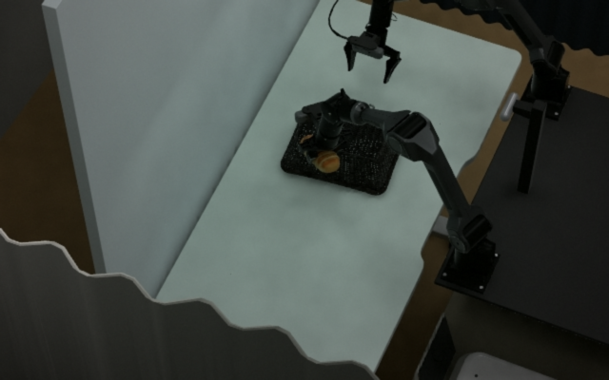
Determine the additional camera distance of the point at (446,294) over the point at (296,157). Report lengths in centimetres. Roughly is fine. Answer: roughly 70 cm
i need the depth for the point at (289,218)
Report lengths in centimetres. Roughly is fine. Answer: roughly 390 cm
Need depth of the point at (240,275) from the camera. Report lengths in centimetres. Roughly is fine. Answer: roughly 379 cm
